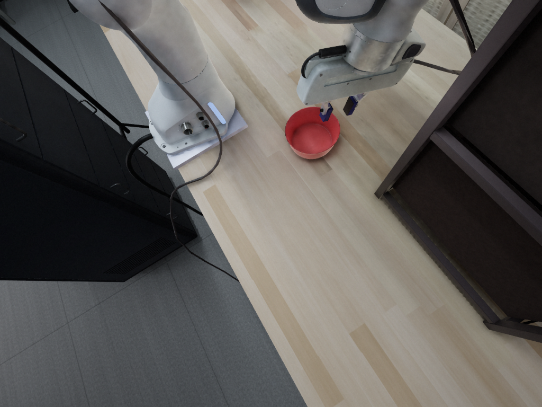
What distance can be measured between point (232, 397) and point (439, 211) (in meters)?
1.202

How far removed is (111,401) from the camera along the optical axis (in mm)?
1180

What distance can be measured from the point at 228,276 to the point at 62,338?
36.40 inches

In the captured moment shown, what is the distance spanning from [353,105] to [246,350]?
3.751 feet

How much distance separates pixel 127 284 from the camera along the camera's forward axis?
134.5 centimetres

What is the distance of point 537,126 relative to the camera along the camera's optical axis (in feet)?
0.699

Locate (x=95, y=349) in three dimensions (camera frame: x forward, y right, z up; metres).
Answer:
(1.263, -0.886, -0.736)

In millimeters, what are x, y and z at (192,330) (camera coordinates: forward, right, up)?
(1229, -383, -623)

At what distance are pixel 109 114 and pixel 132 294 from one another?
915 mm

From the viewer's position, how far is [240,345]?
1180mm

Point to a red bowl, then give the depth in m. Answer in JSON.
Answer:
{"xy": [305, 130], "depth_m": 0.592}

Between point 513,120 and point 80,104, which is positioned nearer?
point 513,120

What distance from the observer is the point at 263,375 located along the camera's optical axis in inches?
44.50

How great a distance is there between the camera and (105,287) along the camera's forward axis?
135.7 cm

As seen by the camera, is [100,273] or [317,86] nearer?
[317,86]

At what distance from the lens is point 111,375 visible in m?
1.215

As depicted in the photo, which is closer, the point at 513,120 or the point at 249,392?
the point at 513,120

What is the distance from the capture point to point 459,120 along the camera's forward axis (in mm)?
275
